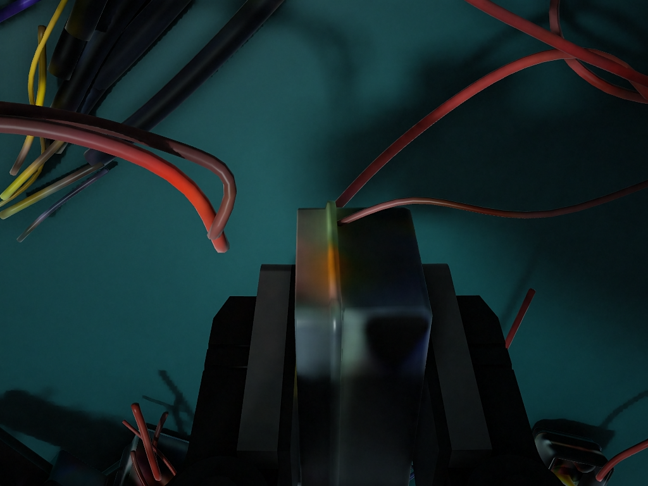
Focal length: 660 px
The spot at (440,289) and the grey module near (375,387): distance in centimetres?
2.0 cm
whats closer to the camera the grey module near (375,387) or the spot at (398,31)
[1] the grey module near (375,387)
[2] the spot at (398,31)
[1]
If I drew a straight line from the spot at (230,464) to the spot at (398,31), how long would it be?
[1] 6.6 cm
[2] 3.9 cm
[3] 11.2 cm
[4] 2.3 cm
[3]
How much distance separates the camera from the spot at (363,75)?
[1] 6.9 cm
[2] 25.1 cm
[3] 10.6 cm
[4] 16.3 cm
[4]
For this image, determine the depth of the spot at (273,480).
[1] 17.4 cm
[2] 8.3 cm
[2]
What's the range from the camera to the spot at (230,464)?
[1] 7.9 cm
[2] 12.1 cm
[1]
